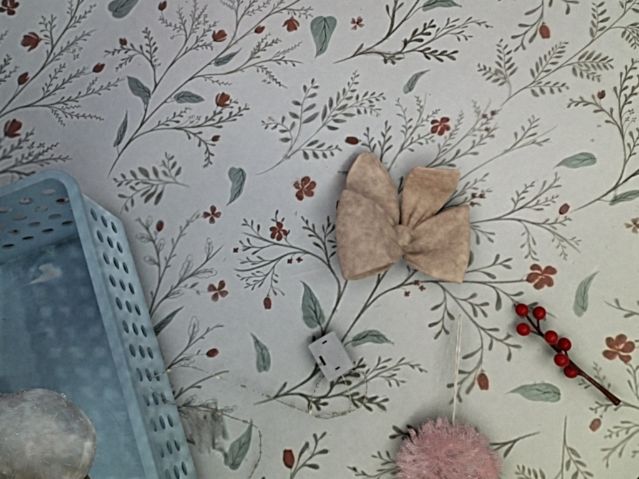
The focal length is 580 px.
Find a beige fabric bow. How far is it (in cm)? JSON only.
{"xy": [442, 251], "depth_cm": 36.9}
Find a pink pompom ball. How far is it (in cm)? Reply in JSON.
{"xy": [442, 455], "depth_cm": 32.7}
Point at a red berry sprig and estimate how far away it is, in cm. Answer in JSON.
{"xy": [574, 369], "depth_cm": 35.8}
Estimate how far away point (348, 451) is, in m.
0.370
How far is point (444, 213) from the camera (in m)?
0.381
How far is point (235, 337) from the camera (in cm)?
39.4
